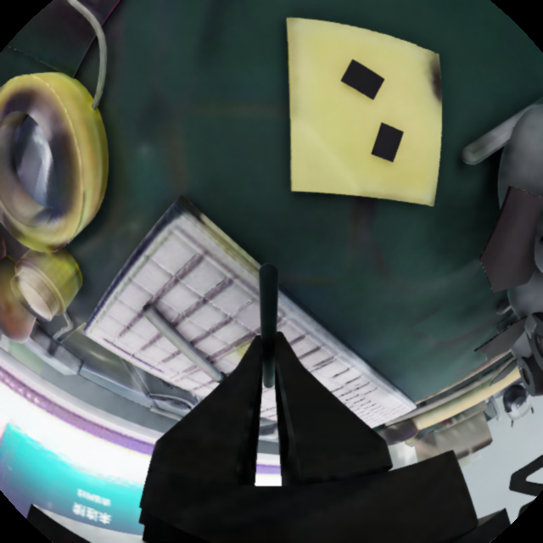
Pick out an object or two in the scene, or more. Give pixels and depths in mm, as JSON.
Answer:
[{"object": "yellow tape roll", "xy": [86, 139], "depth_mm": 67}]

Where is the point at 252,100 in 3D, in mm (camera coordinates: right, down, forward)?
(-8, -67, 78)

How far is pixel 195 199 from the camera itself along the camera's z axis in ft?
0.34

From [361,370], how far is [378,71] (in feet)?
0.68

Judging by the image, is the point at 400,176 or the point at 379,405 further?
the point at 379,405

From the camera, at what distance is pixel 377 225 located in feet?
0.37

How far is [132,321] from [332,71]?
0.17 m

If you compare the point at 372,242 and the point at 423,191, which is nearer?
the point at 423,191

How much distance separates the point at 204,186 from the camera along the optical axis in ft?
0.33

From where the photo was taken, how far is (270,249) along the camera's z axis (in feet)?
0.41

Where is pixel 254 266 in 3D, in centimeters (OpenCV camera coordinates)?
(-0.9, -0.2, 12.1)

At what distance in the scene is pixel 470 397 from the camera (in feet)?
0.91

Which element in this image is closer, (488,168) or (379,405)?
(488,168)

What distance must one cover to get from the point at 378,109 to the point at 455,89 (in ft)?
0.16

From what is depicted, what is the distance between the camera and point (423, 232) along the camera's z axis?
11.6 cm

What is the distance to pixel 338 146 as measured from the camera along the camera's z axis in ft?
0.28

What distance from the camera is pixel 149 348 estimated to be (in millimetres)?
150

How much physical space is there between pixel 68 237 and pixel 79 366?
0.721 feet
